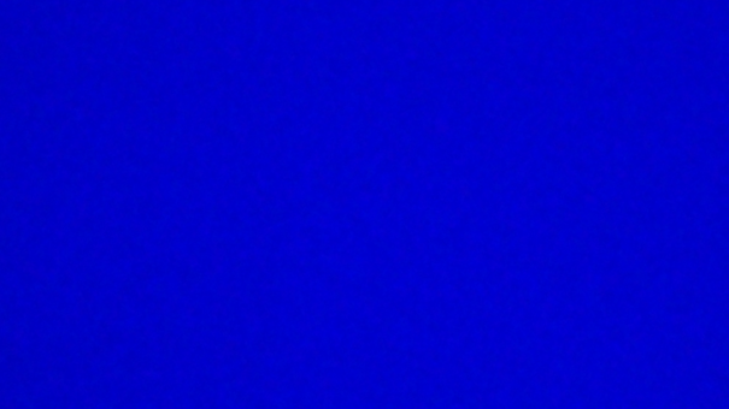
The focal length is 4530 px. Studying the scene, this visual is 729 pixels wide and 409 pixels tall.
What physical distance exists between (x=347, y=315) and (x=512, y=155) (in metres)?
0.043

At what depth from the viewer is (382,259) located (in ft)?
2.707

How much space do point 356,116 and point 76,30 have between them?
0.054 meters

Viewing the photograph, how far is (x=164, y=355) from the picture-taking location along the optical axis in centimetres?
81.8

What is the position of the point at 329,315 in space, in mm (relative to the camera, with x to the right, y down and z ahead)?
(-6, 20, 821)

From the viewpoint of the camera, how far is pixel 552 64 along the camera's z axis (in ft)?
2.749

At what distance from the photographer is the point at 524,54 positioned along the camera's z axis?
0.838 m

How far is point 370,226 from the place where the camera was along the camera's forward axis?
2.713 ft

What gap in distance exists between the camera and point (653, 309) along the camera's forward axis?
82.4cm

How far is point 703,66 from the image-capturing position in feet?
2.752

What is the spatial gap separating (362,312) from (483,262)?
2.4cm

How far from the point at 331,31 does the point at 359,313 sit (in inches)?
2.14

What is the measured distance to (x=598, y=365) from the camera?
2.692 ft

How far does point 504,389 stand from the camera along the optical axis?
0.819m

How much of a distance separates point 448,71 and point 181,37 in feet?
0.163

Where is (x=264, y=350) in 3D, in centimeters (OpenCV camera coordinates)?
(-1.8, 2.6, 81.9)

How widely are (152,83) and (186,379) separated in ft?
0.186

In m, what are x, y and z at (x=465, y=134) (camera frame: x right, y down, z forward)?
(0.019, -0.013, 0.833)
